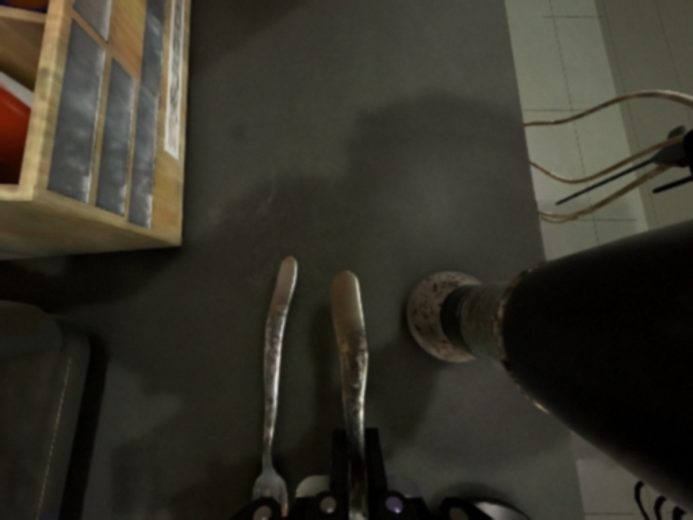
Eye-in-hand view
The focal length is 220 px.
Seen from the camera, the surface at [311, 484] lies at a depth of 8.4 cm.
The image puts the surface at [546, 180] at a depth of 110.5 cm.
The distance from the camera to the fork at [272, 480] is 14.3 cm.
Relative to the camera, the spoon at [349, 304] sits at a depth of 11.9 cm.
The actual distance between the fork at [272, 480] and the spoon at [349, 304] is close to 12.9 cm.
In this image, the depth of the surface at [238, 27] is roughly 20.7 cm.
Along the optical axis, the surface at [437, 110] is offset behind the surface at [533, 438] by 4.1 cm.
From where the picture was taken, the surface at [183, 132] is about 17.9 cm away.
